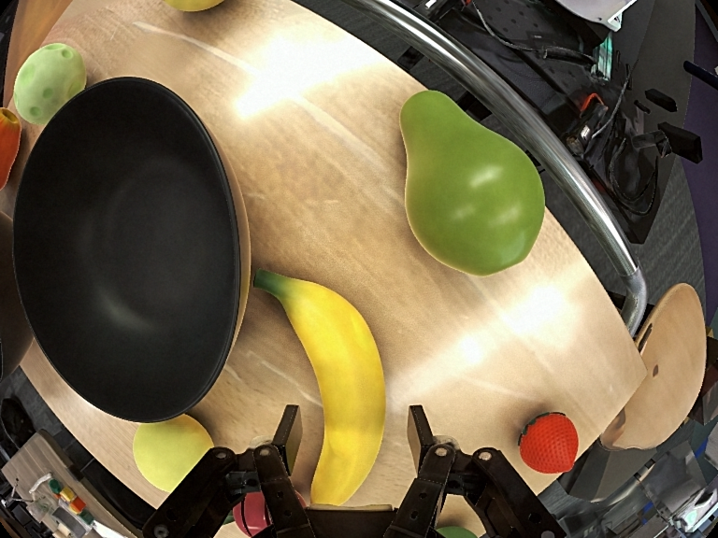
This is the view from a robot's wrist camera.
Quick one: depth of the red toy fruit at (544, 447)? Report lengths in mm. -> 150 millimetres
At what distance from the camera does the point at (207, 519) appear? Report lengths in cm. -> 8 centimetres
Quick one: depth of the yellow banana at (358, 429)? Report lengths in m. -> 0.14 metres
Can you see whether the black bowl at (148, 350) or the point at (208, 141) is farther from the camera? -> The black bowl at (148, 350)
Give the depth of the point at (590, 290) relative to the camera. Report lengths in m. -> 0.17 metres
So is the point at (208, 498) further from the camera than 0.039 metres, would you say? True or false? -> True
